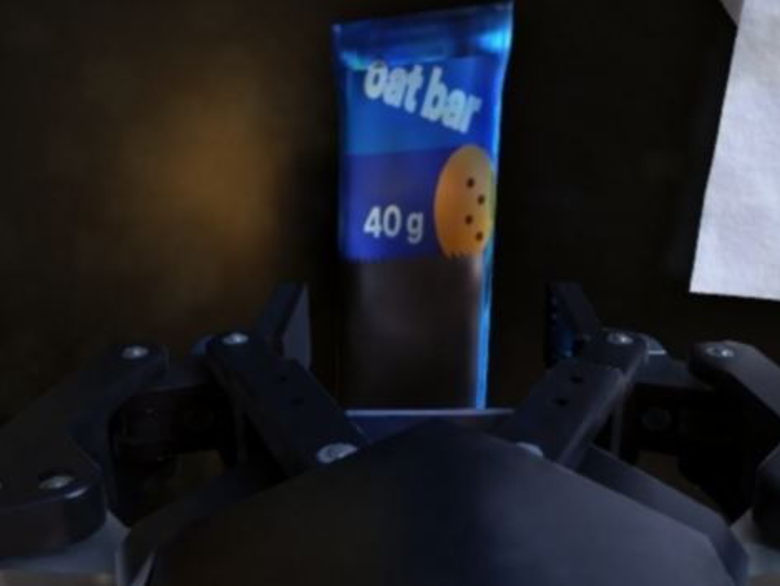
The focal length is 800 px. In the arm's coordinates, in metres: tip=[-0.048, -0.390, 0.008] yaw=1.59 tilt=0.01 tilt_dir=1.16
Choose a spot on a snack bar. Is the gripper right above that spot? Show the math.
Snack bar: at (415, 75)
Going straight down, the gripper lands at: (426, 303)
Error right in the picture: about -0.003 m
Error up in the picture: about 0.060 m
Picture right, in the arm's axes = (cos(yaw), sin(yaw)) = (cos(1.59), sin(1.59)) = (-0.019, 1.000)
Picture up, in the arm's axes = (-sin(yaw), cos(yaw)) = (-1.000, -0.019)
Move = error right * picture right + error up * picture up = -0.003 * (-0.019, 1.000) + 0.060 * (-1.000, -0.019) = (-0.060, -0.004) m
Goal = tip + move = (-0.048, -0.390) + (-0.060, -0.004) = (-0.108, -0.394) m
Length of the move = sqrt((-0.060)^2 + (-0.004)^2) = 0.060 m
Lined up (within 0.02 m)? 0.060 >= 0.02, so no
